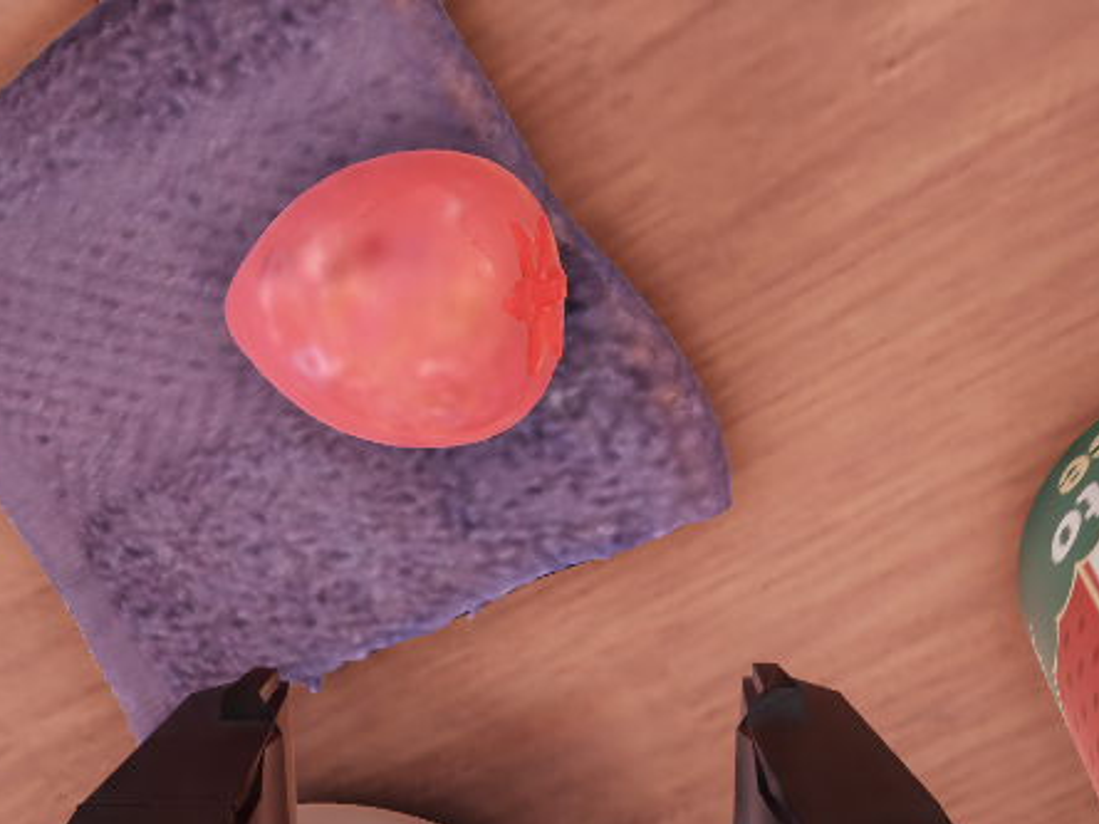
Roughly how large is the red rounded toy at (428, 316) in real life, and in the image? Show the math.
True size ~ 4.0 cm
Edges: (304, 192), (526, 414)
Apparent size = sqrt((526 - 304)**2 + (414 - 192)**2) = 314 px
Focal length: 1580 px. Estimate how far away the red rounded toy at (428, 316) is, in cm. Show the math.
Depth = focal length * true size / apparent size = 1580 * 4.0 / 314 = 20.1 cm
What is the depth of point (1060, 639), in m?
0.220
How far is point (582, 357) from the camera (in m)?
0.228
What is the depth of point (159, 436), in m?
0.237
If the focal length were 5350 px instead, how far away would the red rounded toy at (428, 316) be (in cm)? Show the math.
Depth = focal length * true size / apparent size = 5350 * 4.0 / 314 = 68.2 cm
